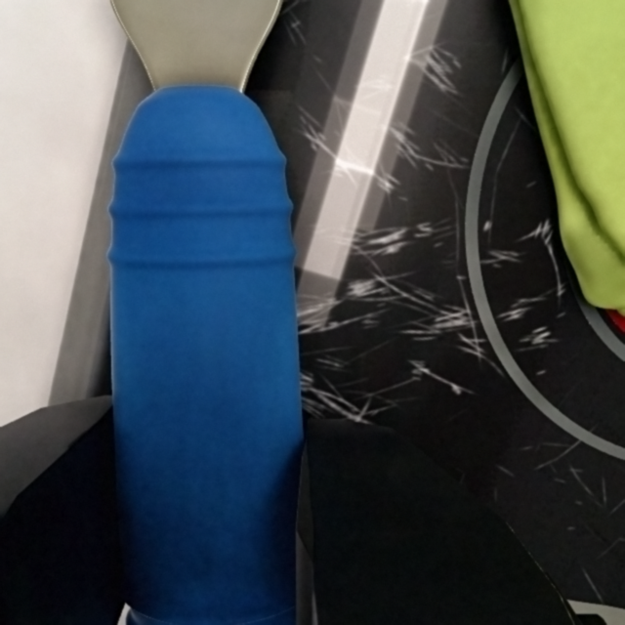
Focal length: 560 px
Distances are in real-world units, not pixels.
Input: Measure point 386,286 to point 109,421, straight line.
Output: about 1.9 inches
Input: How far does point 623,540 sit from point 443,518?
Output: about 3.3 inches
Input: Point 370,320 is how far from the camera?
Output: about 3.7 inches
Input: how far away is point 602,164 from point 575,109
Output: about 0.3 inches
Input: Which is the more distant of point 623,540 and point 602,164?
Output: point 623,540
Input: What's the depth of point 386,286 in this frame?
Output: about 3.6 inches
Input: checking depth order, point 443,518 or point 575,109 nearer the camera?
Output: point 443,518
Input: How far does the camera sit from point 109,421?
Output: about 2.4 inches
